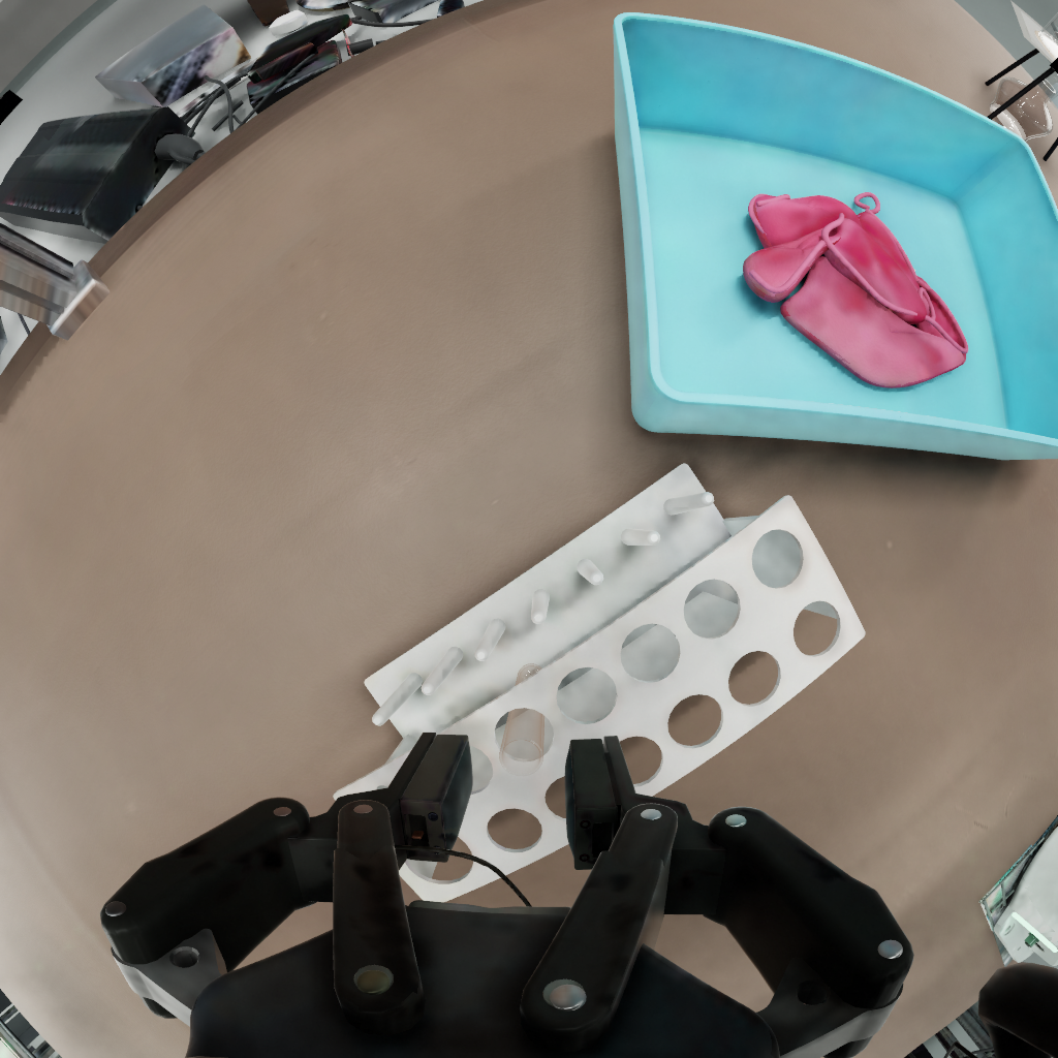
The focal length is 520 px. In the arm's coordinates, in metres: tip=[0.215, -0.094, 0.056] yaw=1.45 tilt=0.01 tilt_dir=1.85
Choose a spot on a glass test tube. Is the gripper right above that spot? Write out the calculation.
Glass test tube: pixel (522, 729)
Spot straight below the gripper: (531, 675)
Gap right in the picture ≈ 0.001 m
Gap up in the picture ≈ 0.009 m (as if seen from straight overhead; perspective puts the point's pixel below the landing spot)
Picture right, in the arm's axes = (cos(yaw), sin(yaw)) = (cos(1.45), sin(1.45)) = (0.121, 0.993)
Picture up, in the arm's axes = (-sin(yaw), cos(yaw)) = (-0.993, 0.121)
Move = gap right × picture right + gap up × picture up = 0.001 × (0.121, 0.993) + 0.009 × (-0.993, 0.121) = (-0.009, 0.002) m
Target = tip + move = (0.215, -0.094) + (-0.009, 0.002) = (0.206, -0.092) m
Length of the move = √((-0.009)² + 0.002²) = 0.009 m
Lined up (within 0.02 m)? 0.009 < 0.02, so yes
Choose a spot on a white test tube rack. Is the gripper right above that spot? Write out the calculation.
White test tube rack: pixel (667, 585)
Spot straight below the gripper: (531, 675)
Gap right in the picture ≈ 0.054 m
Gap up in the picture ≈ 0.057 m
Picture right, in the arm's axes = (cos(yaw), sin(yaw)) = (cos(1.45), sin(1.45)) = (0.121, 0.993)
Picture up, in the arm's axes = (-sin(yaw), cos(yaw)) = (-0.993, 0.121)
Move = gap right × picture right + gap up × picture up = 0.054 × (0.121, 0.993) + 0.057 × (-0.993, 0.121) = (-0.050, 0.061) m
Target = tip + move = (0.215, -0.094) + (-0.050, 0.061) = (0.165, -0.033) m
Length of the move = √((-0.050)² + 0.061²) = 0.079 m
Lined up (within 0.02 m)? 0.079 ≥ 0.02, so no
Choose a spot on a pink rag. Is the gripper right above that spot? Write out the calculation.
Pink rag: pixel (847, 296)
Spot straight below the gripper: (531, 675)
Gap right in the picture ≈ 0.196 m
Gap up in the picture ≈ 0.215 m
Picture right, in the arm's axes = (cos(yaw), sin(yaw)) = (cos(1.45), sin(1.45)) = (0.121, 0.993)
Picture up, in the arm's axes = (-sin(yaw), cos(yaw)) = (-0.993, 0.121)
Move = gap right × picture right + gap up × picture up = 0.196 × (0.121, 0.993) + 0.215 × (-0.993, 0.121) = (-0.190, 0.221) m
Target = tip + move = (0.215, -0.094) + (-0.190, 0.221) = (0.025, 0.127) m
Length of the move = √((-0.190)² + 0.221²) = 0.291 m
Lined up (within 0.02 m)? 0.291 ≥ 0.02, so no
